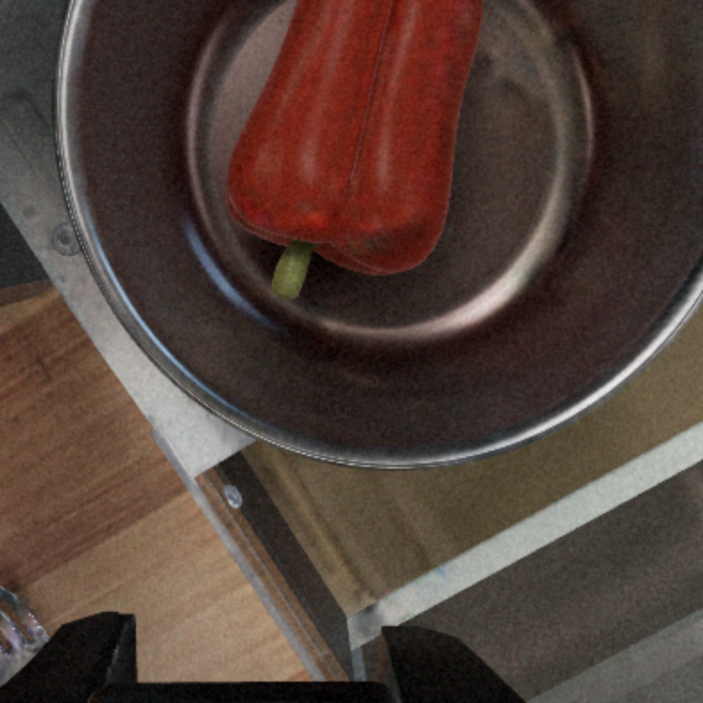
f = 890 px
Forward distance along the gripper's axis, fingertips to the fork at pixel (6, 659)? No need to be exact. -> 0.09 meters
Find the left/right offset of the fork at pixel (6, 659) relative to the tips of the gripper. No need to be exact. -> 0.07 meters left
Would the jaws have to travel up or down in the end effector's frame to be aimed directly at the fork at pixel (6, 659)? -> down
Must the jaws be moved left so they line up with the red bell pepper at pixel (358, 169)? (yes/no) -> no
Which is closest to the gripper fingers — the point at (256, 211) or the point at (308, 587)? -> the point at (256, 211)
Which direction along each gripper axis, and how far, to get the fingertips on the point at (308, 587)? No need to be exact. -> 0.01 meters right; 0.05 meters down; 0.14 meters forward
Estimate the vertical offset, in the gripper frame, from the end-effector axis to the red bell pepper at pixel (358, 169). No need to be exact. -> 0.08 meters up
